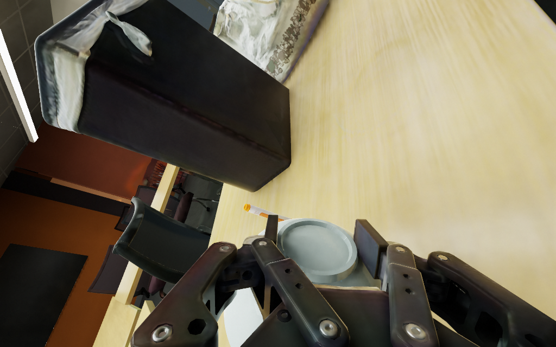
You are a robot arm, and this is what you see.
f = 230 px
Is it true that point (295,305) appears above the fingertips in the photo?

no

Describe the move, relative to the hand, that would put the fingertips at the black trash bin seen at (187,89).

18.5 centimeters to the left; 12.6 centimeters up; 26.9 centimeters forward

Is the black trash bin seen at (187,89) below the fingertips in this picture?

no

